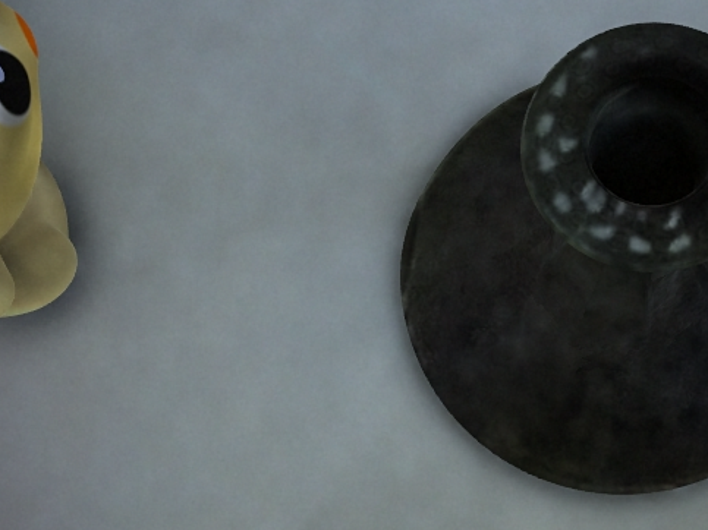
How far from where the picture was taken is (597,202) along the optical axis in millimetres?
221

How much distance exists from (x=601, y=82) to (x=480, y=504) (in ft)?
0.370

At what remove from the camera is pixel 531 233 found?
0.972 ft

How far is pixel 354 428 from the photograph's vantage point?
31.1 cm

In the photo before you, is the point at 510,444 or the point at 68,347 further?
the point at 68,347

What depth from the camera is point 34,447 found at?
0.320m

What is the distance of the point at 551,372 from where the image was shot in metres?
0.296

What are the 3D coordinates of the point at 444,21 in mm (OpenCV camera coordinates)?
(21, -57, 331)

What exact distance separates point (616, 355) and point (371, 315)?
0.058 meters

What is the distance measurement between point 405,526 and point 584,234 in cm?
10.7

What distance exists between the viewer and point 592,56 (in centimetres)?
22.7

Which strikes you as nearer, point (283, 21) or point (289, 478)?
point (289, 478)

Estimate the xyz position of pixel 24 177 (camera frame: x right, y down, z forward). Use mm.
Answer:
(-59, -16, 261)

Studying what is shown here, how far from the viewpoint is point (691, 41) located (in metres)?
0.226

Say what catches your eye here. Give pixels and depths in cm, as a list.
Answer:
- black candle holder (655, 289): 27.4 cm

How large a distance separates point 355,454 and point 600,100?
11.5 centimetres

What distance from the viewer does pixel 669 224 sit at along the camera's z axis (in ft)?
0.718
